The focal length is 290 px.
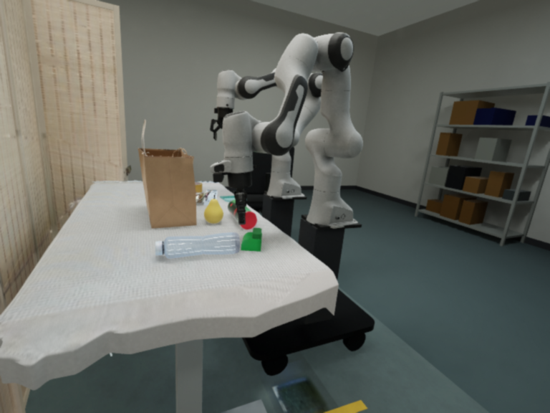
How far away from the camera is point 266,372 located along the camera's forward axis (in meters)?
1.30

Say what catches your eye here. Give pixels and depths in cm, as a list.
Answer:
- paper bag (170, 178): 99.5 cm
- plastic bottle (175, 251): 77.7 cm
- yellow pear (215, 211): 109.4 cm
- green toy block (252, 237): 89.0 cm

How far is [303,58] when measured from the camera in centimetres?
89.6

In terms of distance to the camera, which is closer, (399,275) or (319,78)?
(319,78)

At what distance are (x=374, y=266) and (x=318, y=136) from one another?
178.6 centimetres

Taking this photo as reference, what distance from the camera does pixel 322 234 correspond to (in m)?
1.18

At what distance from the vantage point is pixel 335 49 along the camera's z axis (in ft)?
3.02

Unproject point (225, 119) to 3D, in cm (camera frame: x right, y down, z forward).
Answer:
(-14.3, -25.4, 83.9)

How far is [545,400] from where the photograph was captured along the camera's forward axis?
4.324 feet

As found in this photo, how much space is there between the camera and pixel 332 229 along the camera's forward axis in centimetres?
117.2

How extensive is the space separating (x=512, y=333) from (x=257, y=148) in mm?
2016

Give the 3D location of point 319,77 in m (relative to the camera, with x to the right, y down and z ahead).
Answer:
(0.232, -0.670, 1.487)

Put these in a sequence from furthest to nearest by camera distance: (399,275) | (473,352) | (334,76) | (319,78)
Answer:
(399,275), (473,352), (319,78), (334,76)

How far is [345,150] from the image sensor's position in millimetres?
1071

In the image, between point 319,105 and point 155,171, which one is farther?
point 319,105

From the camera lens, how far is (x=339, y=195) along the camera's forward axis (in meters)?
1.19

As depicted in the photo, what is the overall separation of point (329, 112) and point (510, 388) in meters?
1.55

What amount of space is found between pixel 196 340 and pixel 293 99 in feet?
2.63
